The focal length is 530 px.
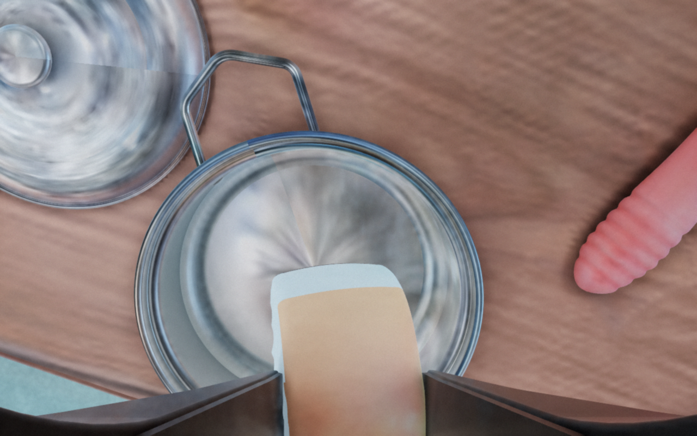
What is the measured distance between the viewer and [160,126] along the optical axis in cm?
16.2

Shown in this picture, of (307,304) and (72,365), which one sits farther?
(72,365)

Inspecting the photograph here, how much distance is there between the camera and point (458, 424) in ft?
0.231

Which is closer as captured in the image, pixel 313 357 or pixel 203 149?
pixel 313 357

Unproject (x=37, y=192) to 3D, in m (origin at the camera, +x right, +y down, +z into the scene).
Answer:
(-0.099, -0.008, 0.169)

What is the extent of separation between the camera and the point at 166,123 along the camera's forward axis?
0.163m

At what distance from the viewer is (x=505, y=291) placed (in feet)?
0.604

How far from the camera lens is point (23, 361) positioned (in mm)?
190

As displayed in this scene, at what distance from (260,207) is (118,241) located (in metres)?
0.050

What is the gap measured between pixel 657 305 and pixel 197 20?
17.9 cm

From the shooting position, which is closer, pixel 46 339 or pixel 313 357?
pixel 313 357

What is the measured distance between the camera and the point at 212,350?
0.598 ft

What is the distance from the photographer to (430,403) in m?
0.090

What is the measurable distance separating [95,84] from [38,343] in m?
0.096

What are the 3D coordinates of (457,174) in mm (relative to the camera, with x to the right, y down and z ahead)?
(36, -14, 175)

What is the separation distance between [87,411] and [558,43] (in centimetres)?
16.4

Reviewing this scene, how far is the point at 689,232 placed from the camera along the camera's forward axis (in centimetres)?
18.0
